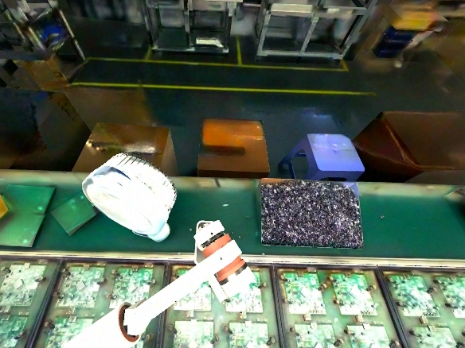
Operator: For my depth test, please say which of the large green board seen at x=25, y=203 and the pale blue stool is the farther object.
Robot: The pale blue stool
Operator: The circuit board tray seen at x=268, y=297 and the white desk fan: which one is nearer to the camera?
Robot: The white desk fan
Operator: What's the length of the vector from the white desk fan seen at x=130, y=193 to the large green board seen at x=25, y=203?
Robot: 48.8 cm
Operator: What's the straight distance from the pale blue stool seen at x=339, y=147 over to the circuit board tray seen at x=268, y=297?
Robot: 102.6 cm
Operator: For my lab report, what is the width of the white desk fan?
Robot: 21.0 cm
